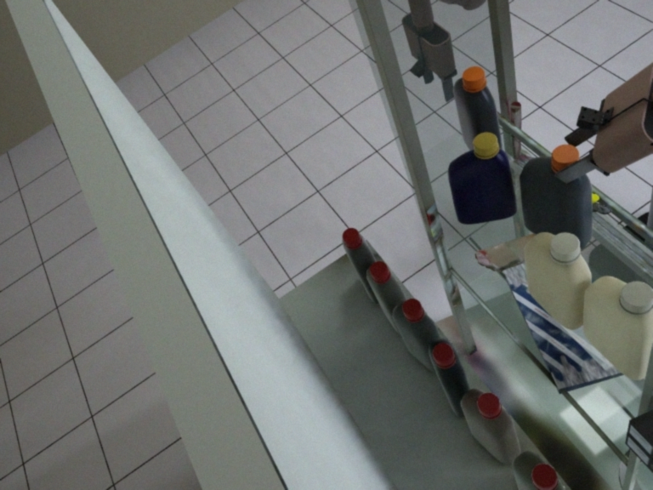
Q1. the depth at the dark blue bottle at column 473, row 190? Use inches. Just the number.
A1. 48.6

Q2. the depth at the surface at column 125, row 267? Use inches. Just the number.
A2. 21.7

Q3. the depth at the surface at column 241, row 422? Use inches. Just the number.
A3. 17.1

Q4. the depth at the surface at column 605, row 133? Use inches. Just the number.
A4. 37.0

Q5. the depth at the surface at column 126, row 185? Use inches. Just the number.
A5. 24.1

